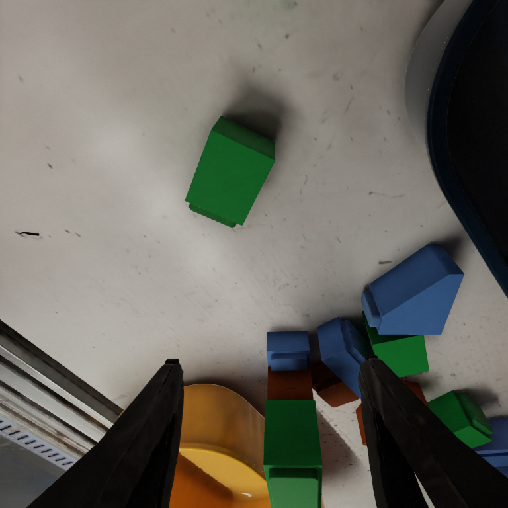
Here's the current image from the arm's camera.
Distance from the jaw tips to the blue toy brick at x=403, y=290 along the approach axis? It's 9 cm.
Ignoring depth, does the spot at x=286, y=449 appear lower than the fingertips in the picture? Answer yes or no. Yes.
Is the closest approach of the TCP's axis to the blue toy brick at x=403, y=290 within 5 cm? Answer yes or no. no
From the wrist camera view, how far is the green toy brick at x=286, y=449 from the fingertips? Looks like 11 cm.
